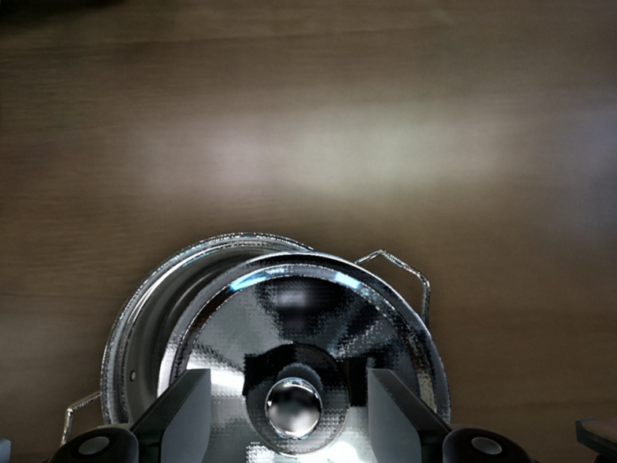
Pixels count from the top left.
Find the distance between the point at <212, 454> and the camera. (in cm) Roughly is fine. Leave out the unit.
11
What's the depth of the point at <47, 378> in this frame? (in cm) Roughly is fine. Leave out the unit.
13
What is the distance between the point at <391, 28> and the point at <47, 378>, measured point to point? (in cm) Roughly is fine. Leave out the unit.
23
Depth estimate for the point at <391, 28>, please. (in cm) Roughly is fine. Leave out the unit.
16
Identify the one closer to the camera: the point at <38, 208> or the point at <166, 382>.
point at <166, 382>
Compute the norm of the vector from the point at <166, 382> to the point at <38, 208>. (in cm) Roughly is fine. Leave out the unit.
10
